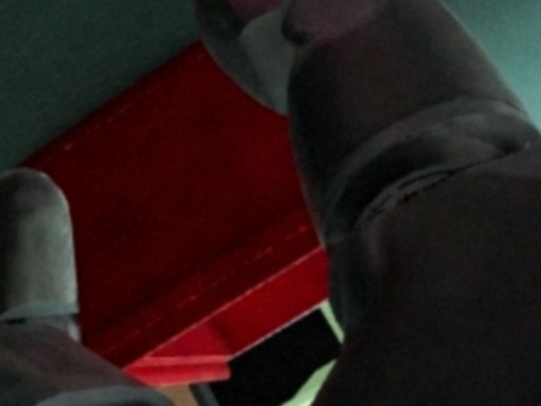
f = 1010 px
Query: Can you tell how far the spot at pixel 325,11 is from the camera? Tell me briefly.
Result: Somewhere near 11.0 centimeters.
Query: Depth to the spot at pixel 462,139, please. Answer in a sentence.
Result: It's 8.9 centimeters away.
Query: Which is nearest the camera out of the spot at pixel 369,161 and the spot at pixel 505,57? Answer in a sentence.
Result: The spot at pixel 369,161 is in front.
Query: At what distance from the camera does the spot at pixel 108,344 appear? Tell me briefly.
Result: 29.6 centimeters, roughly.
Query: what is distance of the spot at pixel 165,164 to the camera
Tell me briefly.
Result: Maybe 30.4 centimeters.
Query: Give me the direct distance from the spot at pixel 325,11 to the spot at pixel 165,164. Tell me briefly.
Result: Close to 19.7 centimeters.
